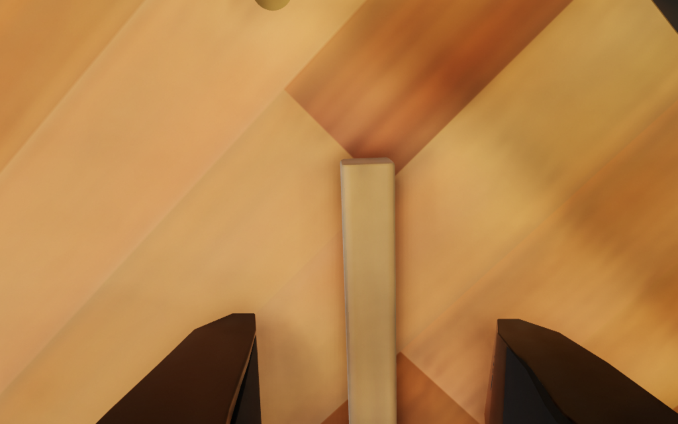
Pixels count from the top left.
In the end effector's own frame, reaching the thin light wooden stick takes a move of 0.1 centimetres left, 2.0 centimetres up and 1.1 centimetres forward.
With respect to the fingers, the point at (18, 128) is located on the left.
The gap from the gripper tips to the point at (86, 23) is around 8.8 centimetres.
